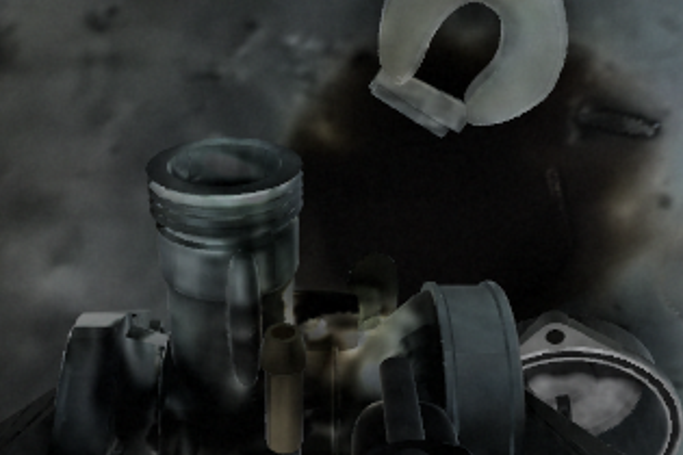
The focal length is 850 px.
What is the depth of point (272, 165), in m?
0.133
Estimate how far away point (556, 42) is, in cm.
17.2
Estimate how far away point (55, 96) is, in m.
0.160
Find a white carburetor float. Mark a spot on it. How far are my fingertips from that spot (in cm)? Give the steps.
Where the fingertips would meet: pixel (286, 374), depth ~ 14.5 cm
White carburetor float: pixel (512, 74), depth ~ 17.7 cm
Ahead = object depth - fingertip depth = 17.7 - 14.5 = 3.2 cm
Right of the fingertips ~ 4.7 cm
Down from the fingertips ~ -5.9 cm
Total distance = sqrt(ahead**2 + right**2 + down**2) = sqrt(3.2**2 + 4.7**2 + (-5.9)**2) = 8.2 cm
